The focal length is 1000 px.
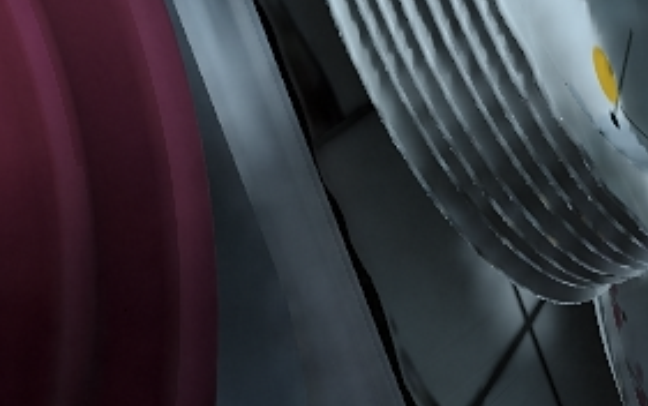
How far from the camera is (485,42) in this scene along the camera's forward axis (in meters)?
0.270

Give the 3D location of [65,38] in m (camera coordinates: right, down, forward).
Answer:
(-0.067, -0.042, 0.251)

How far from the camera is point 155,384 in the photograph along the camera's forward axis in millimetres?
234

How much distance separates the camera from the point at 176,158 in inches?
9.63

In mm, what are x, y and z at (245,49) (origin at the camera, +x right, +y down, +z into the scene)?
(-22, -44, 283)

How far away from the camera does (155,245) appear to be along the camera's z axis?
0.243 m

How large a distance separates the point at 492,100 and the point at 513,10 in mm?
26

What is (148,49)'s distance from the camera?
0.244 meters

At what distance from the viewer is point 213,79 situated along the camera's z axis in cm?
26.9

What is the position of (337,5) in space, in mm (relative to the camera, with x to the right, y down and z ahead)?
(3, -51, 258)

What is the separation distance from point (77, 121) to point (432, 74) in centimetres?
9.7

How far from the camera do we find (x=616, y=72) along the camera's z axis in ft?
1.209

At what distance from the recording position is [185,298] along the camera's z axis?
23.9 cm

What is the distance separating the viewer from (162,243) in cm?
24.2
